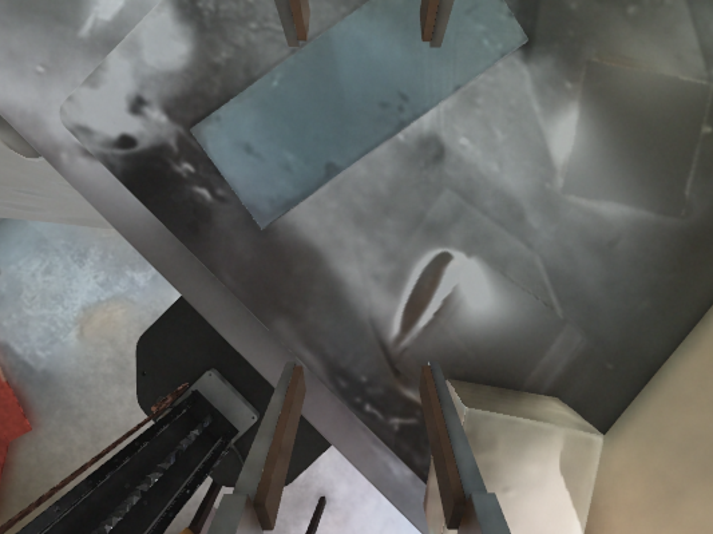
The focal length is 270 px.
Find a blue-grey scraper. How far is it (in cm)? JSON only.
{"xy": [332, 119], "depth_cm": 16.4}
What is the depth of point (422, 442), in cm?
17.7
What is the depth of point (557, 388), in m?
0.175
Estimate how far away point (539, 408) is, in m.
0.155
